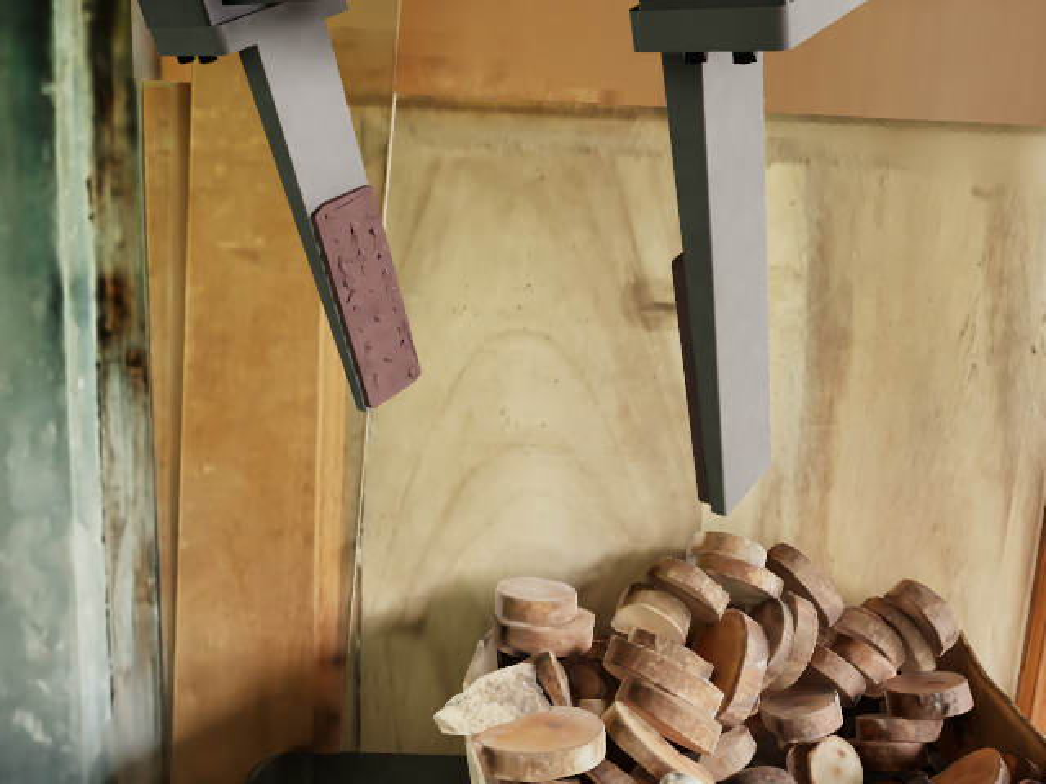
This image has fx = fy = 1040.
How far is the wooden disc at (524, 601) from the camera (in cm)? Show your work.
Real size ≈ 6.0 cm
Edge pixels: (495, 601), (576, 601)
Size in pixels = 576 - 495 = 81 px
Depth = focal length * real size / size in pixels = 1040 * 6.0 / 81 = 77.0 cm
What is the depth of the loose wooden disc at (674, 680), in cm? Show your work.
Real size ≈ 8.3 cm
Edge pixels: (606, 652), (722, 700)
Size in pixels = sqrt((722 - 606)^2 + (700 - 652)^2) = 126 px
Depth = focal length * real size / size in pixels = 1040 * 8.3 / 126 = 68.5 cm
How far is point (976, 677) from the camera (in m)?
0.75
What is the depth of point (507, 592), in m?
0.77
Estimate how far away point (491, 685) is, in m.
0.67
